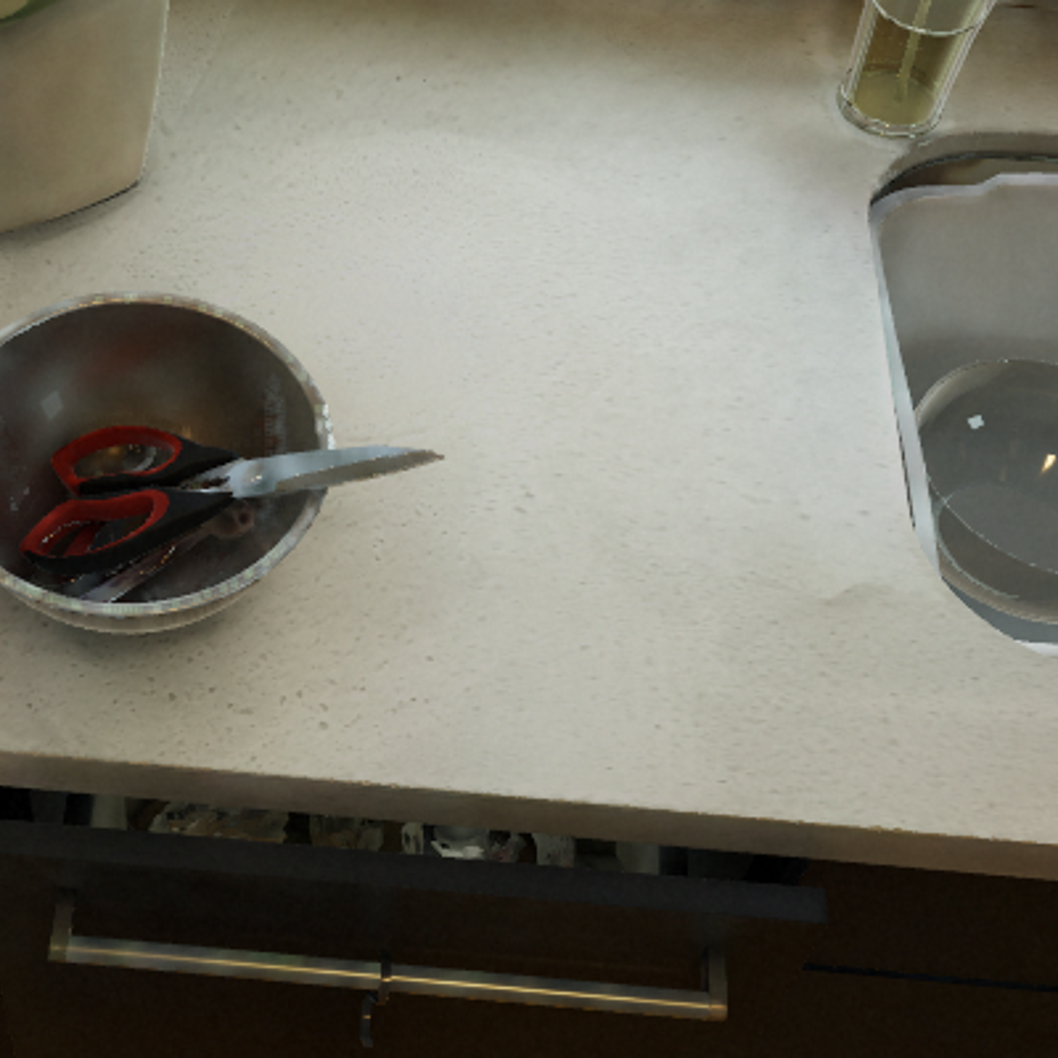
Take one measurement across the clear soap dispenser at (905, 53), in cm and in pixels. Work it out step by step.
Physical span: about 6.4 cm
Opposite edges: (857, 31), (954, 77)
Span in the image = sqrt((954 - 857)^2 + (77 - 31)^2) = 107 px
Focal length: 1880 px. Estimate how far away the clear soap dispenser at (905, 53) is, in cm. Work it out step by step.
Distance = focal length * physical span / span in the image = 1880 * 6.4 / 107 = 112.4 cm
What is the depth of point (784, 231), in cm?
111.8
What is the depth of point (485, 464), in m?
1.010
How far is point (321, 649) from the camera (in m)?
0.938
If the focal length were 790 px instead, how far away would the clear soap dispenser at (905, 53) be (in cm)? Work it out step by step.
Distance = focal length * physical span / span in the image = 790 * 6.4 / 107 = 47.3 cm
